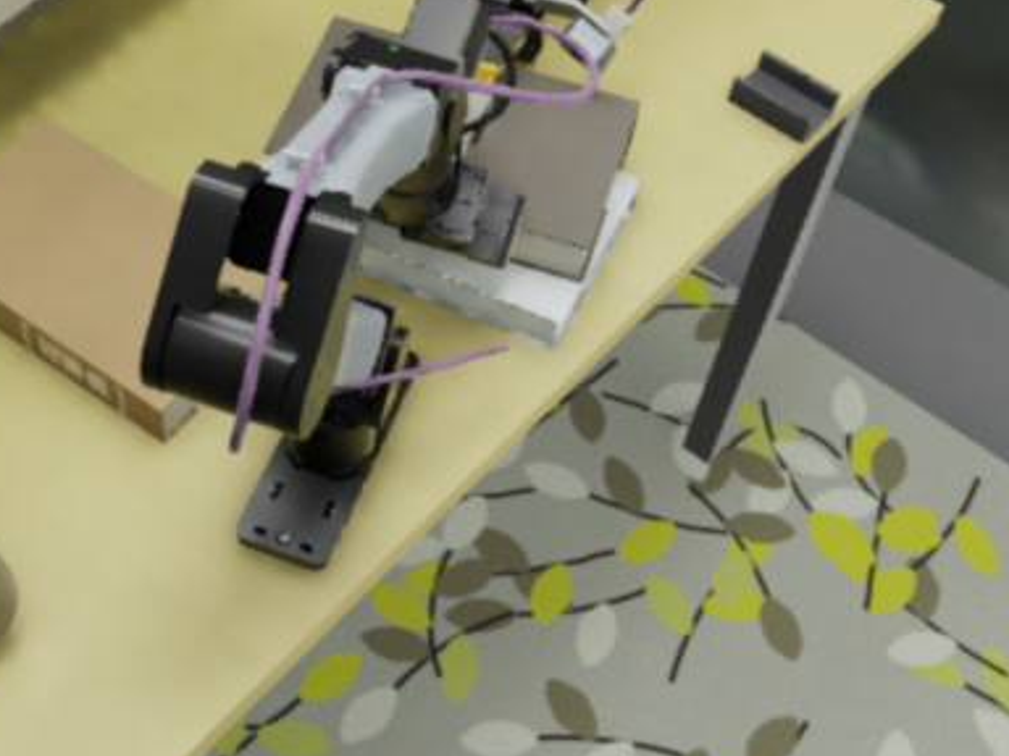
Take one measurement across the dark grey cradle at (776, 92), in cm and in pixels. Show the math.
True size ≈ 7.8 cm
Edge pixels: (749, 76), (824, 121)
Apparent size = sqrt((824 - 749)^2 + (121 - 76)^2) = 87 px
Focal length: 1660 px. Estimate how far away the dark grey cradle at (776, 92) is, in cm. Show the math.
Depth = focal length * true size / apparent size = 1660 * 7.8 / 87 = 148.8 cm
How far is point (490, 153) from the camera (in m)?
1.299
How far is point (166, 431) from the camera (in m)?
1.221
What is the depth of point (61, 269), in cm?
125.8
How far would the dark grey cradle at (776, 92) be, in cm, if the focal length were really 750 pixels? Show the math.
Depth = focal length * true size / apparent size = 750 * 7.8 / 87 = 67.2 cm
